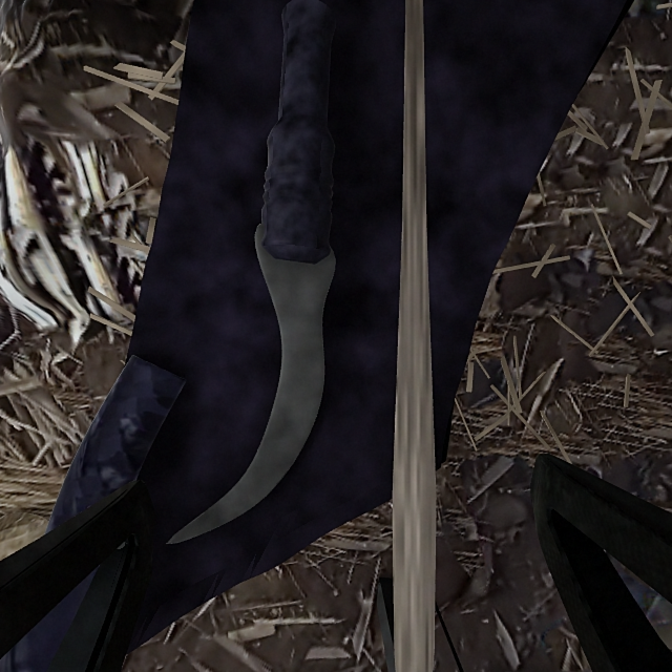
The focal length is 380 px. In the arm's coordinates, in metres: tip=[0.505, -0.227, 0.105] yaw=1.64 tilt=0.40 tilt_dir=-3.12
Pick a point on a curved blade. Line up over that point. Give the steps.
Curved blade: pixel (298, 272)
Where the gripper would land: (333, 397)
Gap right in the picture ≈ -0.015 m
Gap up in the picture ≈ 0.074 m
Picture right, in the arm's axes = (cos(yaw), sin(yaw)) = (cos(1.64), sin(1.64)) = (-0.069, 0.998)
Picture up, in the arm's axes = (-sin(yaw), cos(yaw)) = (-0.998, -0.069)
Move = gap right · picture right + gap up · picture up = -0.015 · (-0.069, 0.998) + 0.074 · (-0.998, -0.069) = (-0.073, -0.020) m
Goal = tip + move = (0.505, -0.227) + (-0.073, -0.020) = (0.432, -0.247) m
Distance to move = √((-0.073)² + (-0.020)²) = 0.076 m
Lined up already (within 0.02 m)? 0.076 ≥ 0.02, so no
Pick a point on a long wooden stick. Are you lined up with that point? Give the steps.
Long wooden stick: pixel (416, 636)
Where the gripper would land: (333, 397)
Gap right in the picture ≈ 0.034 m
Gap up in the picture ≈ -0.120 m
Picture right, in the arm's axes = (cos(yaw), sin(yaw)) = (cos(1.64), sin(1.64)) = (-0.069, 0.998)
Picture up, in the arm's axes = (-sin(yaw), cos(yaw)) = (-0.998, -0.069)
Move = gap right · picture right + gap up · picture up = 0.034 · (-0.069, 0.998) + (-0.120) · (-0.998, -0.069) = (0.117, 0.042) m
Goal = tip + move = (0.505, -0.227) + (0.117, 0.042) = (0.622, -0.185) m
Distance to move = √(0.117² + 0.042²) = 0.124 m
Lined up (within 0.02 m)? 0.124 ≥ 0.02, so no
